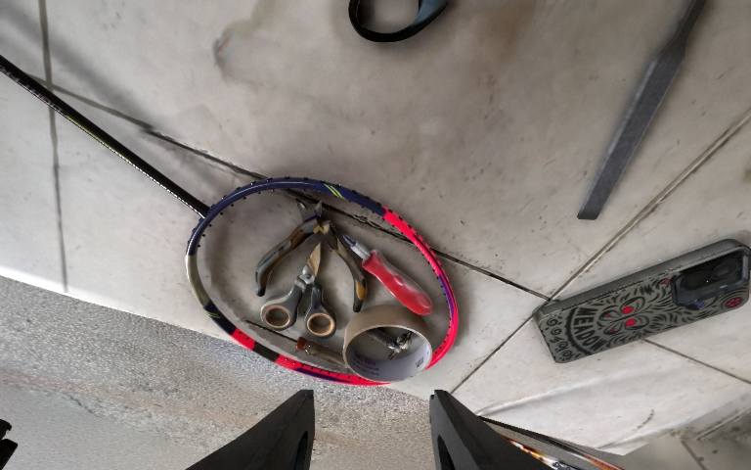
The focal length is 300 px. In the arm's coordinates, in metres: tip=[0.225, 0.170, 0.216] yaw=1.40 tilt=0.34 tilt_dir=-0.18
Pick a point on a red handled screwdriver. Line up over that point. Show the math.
Red handled screwdriver: pixel (396, 277)
Where the gripper would land: (375, 210)
Error right in the picture: about 0.017 m
Error up in the picture: about -0.052 m
Picture right, in the arm's axes = (cos(yaw), sin(yaw)) = (cos(1.40), sin(1.40)) = (0.170, 0.985)
Picture up, in the arm's axes = (-sin(yaw), cos(yaw)) = (-0.985, 0.170)
Move = error right * picture right + error up * picture up = 0.017 * (0.170, 0.985) + (-0.052) * (-0.985, 0.170) = (0.054, 0.008) m
Target = tip + move = (0.225, 0.170) + (0.054, 0.008) = (0.279, 0.178) m
Length of the move = sqrt(0.054^2 + 0.008^2) = 0.055 m
Already lined up (within 0.02 m)? 0.055 >= 0.02, so no
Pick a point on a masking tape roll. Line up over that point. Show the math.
Masking tape roll: pixel (375, 373)
Where the gripper would land: (375, 210)
Error right in the picture: about 0.000 m
Error up in the picture: about -0.173 m
Picture right, in the arm's axes = (cos(yaw), sin(yaw)) = (cos(1.40), sin(1.40)) = (0.170, 0.985)
Picture up, in the arm's axes = (-sin(yaw), cos(yaw)) = (-0.985, 0.170)
Move = error right * picture right + error up * picture up = 0.000 * (0.170, 0.985) + (-0.173) * (-0.985, 0.170) = (0.170, -0.029) m
Target = tip + move = (0.225, 0.170) + (0.170, -0.029) = (0.395, 0.141) m
Length of the move = sqrt(0.170^2 + (-0.029)^2) = 0.172 m
Already lined up (within 0.02 m)? 0.172 >= 0.02, so no
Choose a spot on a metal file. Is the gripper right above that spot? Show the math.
Metal file: pixel (673, 50)
Where the gripper would land: (375, 210)
Error right in the picture: about 0.162 m
Error up in the picture: about 0.103 m
Picture right, in the arm's axes = (cos(yaw), sin(yaw)) = (cos(1.40), sin(1.40)) = (0.170, 0.985)
Picture up, in the arm's axes = (-sin(yaw), cos(yaw)) = (-0.985, 0.170)
Move = error right * picture right + error up * picture up = 0.162 * (0.170, 0.985) + 0.103 * (-0.985, 0.170) = (-0.074, 0.177) m
Target = tip + move = (0.225, 0.170) + (-0.074, 0.177) = (0.151, 0.347) m
Length of the move = sqrt((-0.074)^2 + 0.177^2) = 0.192 m
Lined up (within 0.02 m)? 0.192 >= 0.02, so no
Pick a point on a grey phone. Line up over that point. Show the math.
Grey phone: pixel (666, 305)
Where the gripper would land: (375, 210)
Error right in the picture: about 0.250 m
Error up in the picture: about -0.084 m
Picture right, in the arm's axes = (cos(yaw), sin(yaw)) = (cos(1.40), sin(1.40)) = (0.170, 0.985)
Picture up, in the arm's axes = (-sin(yaw), cos(yaw)) = (-0.985, 0.170)
Move = error right * picture right + error up * picture up = 0.250 * (0.170, 0.985) + (-0.084) * (-0.985, 0.170) = (0.125, 0.232) m
Target = tip + move = (0.225, 0.170) + (0.125, 0.232) = (0.350, 0.402) m
Length of the move = sqrt(0.125^2 + 0.232^2) = 0.264 m
Already lined up (within 0.02 m)? 0.264 >= 0.02, so no
